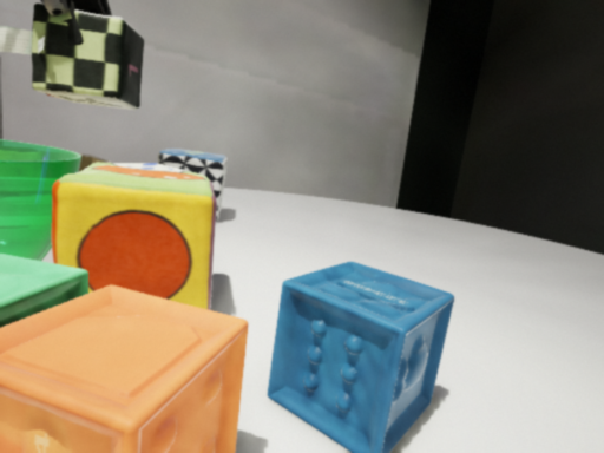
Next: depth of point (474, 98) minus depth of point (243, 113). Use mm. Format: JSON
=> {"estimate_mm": 170}
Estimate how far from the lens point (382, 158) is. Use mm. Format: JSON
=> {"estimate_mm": 1117}
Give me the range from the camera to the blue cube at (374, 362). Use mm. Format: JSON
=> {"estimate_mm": 141}
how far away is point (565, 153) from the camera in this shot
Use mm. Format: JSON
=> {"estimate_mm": 856}
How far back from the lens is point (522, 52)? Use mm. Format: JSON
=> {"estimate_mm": 986}
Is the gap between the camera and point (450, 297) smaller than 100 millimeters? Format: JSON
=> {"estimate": false}
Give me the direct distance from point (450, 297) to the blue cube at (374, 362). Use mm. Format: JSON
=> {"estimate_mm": 48}
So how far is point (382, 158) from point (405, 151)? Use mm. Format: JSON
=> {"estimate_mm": 73}
